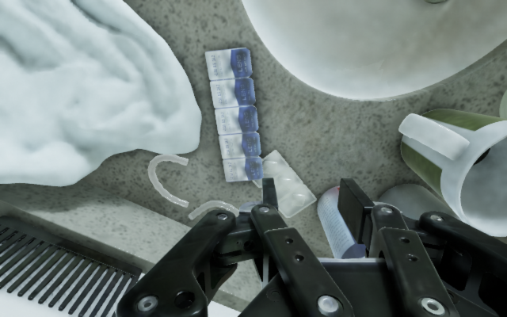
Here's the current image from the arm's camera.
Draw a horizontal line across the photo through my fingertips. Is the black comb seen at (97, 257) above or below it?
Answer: Below.
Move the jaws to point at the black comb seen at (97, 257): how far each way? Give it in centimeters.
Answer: 18.9 centimeters to the left, then 10.7 centimeters down.
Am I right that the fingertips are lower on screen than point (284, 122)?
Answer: Yes.
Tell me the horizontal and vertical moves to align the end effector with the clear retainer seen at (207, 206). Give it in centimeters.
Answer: 9.2 centimeters to the left, then 9.3 centimeters down.
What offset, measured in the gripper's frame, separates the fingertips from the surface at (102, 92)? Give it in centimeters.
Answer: 17.4 centimeters to the left, then 5.1 centimeters up, then 10.3 centimeters forward.
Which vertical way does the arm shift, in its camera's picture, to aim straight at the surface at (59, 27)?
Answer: Up.
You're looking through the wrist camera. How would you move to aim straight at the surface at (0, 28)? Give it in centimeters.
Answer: 25.1 centimeters to the left, then 10.4 centimeters up.
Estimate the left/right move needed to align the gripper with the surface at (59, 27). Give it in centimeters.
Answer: 20.3 centimeters to the left.
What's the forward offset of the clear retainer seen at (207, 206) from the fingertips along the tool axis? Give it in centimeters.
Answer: 14.7 centimeters.
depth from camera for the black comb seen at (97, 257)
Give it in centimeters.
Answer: 26.9 centimeters.
